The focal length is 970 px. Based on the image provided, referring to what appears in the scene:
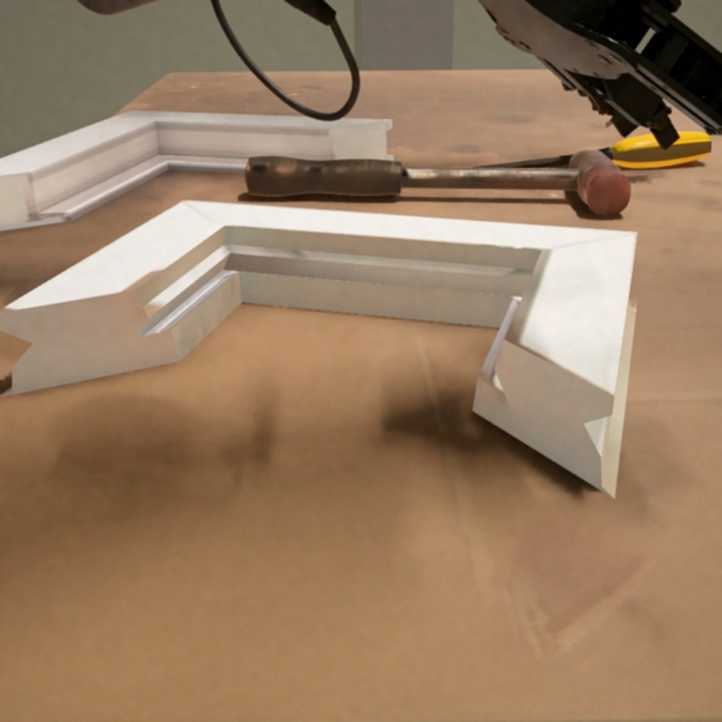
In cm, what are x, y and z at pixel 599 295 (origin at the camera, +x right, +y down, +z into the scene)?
(10.0, -2.7, 40.9)

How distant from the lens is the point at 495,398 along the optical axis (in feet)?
1.241

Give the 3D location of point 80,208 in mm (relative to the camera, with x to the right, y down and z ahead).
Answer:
(-193, -105, 667)

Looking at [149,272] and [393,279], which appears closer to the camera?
[149,272]

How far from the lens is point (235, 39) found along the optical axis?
354 mm

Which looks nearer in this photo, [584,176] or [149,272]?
[149,272]

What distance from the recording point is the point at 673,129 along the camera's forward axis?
2.453 feet

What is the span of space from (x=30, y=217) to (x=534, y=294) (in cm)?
37.9

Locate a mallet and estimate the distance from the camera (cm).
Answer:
(605,188), 64.3 cm

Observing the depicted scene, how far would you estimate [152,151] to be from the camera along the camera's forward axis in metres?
0.800

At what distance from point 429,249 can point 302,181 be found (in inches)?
9.23

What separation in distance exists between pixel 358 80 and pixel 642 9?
0.312 feet

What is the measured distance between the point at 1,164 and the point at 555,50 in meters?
0.437

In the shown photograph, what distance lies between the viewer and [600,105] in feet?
2.622

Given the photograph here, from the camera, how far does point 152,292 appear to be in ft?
1.436

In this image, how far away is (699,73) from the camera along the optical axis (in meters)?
0.316

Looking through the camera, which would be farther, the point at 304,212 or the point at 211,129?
the point at 211,129

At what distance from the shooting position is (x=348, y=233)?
0.495m
